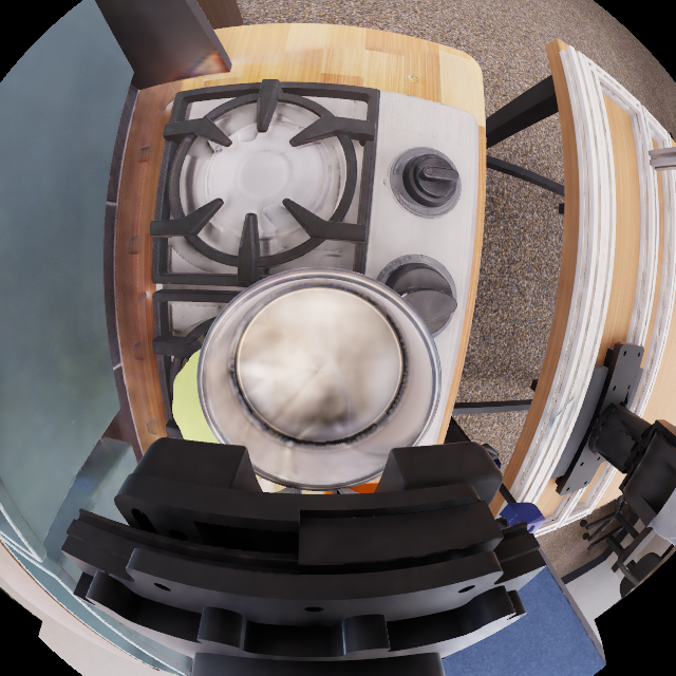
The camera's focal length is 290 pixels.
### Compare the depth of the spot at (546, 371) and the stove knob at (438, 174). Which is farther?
The spot at (546, 371), by depth.

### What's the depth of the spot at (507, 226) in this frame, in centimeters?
Looks like 69.5 centimetres.

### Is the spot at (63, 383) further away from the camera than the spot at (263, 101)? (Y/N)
N

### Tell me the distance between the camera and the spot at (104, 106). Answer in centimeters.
I'd say 8.4 centimetres.

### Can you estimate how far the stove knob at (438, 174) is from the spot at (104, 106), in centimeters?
Looks like 19.6 centimetres.

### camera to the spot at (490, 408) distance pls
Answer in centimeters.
The spot at (490, 408) sits about 66.3 centimetres away.

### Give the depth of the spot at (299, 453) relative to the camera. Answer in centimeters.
13.9 centimetres or so.

